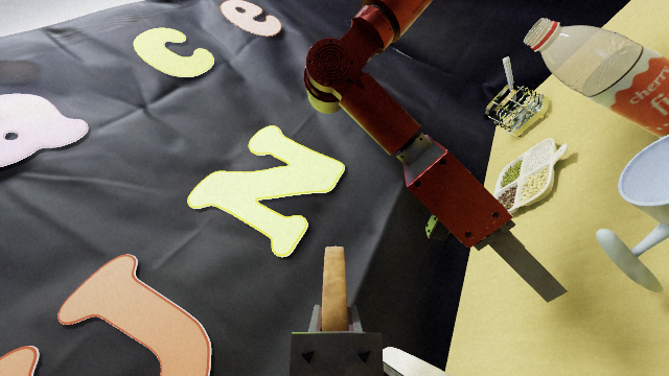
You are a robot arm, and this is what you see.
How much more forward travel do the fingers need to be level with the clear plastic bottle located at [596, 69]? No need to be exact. That'd be 11 centimeters.
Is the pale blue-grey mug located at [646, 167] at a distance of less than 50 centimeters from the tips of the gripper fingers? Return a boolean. True
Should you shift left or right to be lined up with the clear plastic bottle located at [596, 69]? Should be right.
